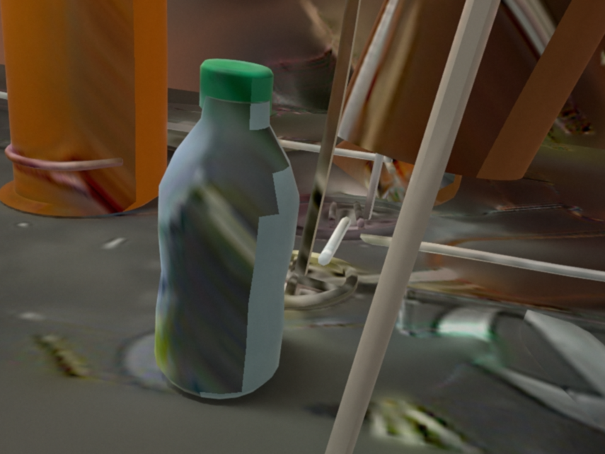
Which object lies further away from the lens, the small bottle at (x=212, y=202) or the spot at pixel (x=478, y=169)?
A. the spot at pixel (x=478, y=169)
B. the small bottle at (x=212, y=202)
A. the spot at pixel (x=478, y=169)
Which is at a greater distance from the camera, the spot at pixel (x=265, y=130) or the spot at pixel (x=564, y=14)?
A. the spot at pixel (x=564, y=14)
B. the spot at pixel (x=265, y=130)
A. the spot at pixel (x=564, y=14)
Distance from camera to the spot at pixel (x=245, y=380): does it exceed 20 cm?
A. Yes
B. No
A. Yes
